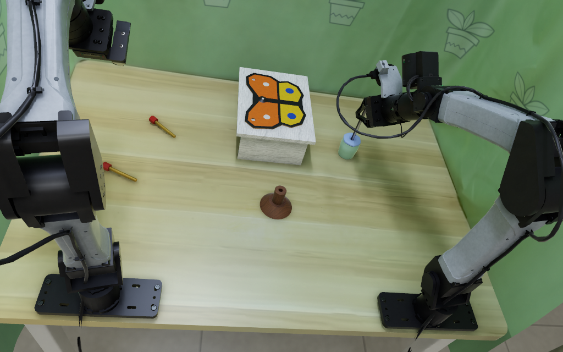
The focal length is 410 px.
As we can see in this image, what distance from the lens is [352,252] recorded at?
2.974 feet

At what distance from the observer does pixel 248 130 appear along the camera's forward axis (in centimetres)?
94.5

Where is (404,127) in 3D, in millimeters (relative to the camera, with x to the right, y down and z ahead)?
(364, -142, 1224)

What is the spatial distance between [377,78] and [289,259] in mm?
433

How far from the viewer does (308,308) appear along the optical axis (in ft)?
2.64

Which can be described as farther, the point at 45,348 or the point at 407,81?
the point at 45,348

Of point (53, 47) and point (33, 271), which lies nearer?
point (53, 47)

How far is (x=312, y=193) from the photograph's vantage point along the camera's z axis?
992 mm

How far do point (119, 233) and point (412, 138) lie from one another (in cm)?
82.6

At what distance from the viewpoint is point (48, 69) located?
0.38 metres

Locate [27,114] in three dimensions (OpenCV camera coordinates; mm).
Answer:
(-223, -54, 363)

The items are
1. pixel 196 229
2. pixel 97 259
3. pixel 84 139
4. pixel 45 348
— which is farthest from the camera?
pixel 45 348

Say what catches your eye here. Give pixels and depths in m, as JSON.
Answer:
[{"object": "green container", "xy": [344, 148], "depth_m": 1.062}, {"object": "butterfly", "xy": [275, 97], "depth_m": 1.035}]

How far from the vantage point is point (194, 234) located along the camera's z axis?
860mm

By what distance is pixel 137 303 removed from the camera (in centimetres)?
73.0

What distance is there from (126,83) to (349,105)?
63.5 centimetres

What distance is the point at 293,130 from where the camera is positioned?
97.3 centimetres

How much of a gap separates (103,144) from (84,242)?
49.2 centimetres
